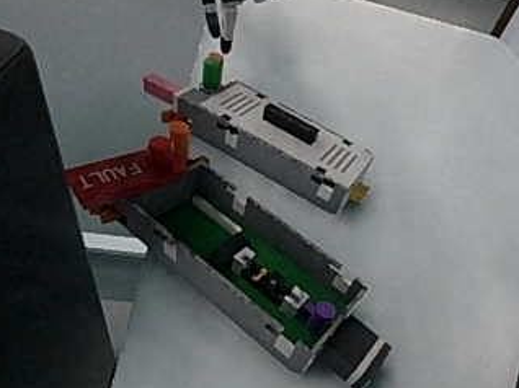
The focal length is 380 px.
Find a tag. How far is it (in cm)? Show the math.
Location: (106, 175)
Endpoints: (71, 190), (185, 161)
Apparent size = sqrt((185 - 71)**2 + (190 - 161)**2) = 118 px
Physical size ~ 7.3 cm
Depth = focal length * physical size / apparent size = 380 * 7.3 / 118 = 23.5 cm
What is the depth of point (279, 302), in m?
0.25
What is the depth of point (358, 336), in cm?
23.6
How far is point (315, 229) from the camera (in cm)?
31.8
